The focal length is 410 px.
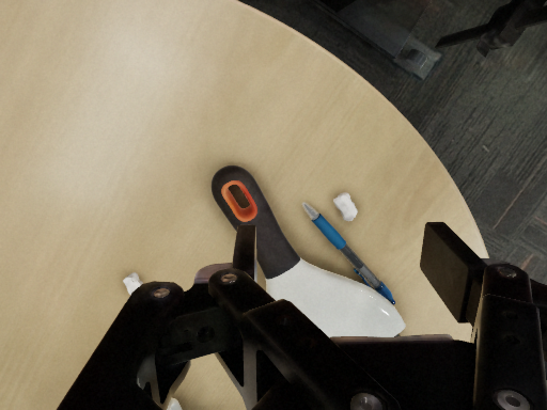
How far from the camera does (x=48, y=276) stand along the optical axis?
0.373 metres

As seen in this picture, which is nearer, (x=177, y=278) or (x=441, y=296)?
(x=441, y=296)

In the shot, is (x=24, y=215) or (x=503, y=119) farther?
(x=503, y=119)

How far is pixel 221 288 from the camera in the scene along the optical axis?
11.3 cm

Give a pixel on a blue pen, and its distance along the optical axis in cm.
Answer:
(366,271), 39.7 cm

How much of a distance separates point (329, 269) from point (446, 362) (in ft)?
1.031

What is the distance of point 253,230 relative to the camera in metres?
0.155

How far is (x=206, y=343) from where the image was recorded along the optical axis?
117 mm

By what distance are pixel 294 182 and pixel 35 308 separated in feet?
0.867

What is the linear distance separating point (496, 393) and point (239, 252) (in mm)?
84

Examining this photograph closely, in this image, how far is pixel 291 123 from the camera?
14.14 inches

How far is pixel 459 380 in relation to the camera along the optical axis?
0.282 ft

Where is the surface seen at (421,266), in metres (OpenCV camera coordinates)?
(0.060, 0.025, 0.168)

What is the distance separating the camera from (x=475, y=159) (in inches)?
46.21

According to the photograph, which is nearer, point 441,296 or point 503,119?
point 441,296

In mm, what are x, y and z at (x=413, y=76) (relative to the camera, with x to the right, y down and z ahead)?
(370, -339, 1087)

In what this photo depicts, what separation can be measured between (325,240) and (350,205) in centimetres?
4.3

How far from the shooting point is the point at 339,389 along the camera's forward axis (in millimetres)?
75
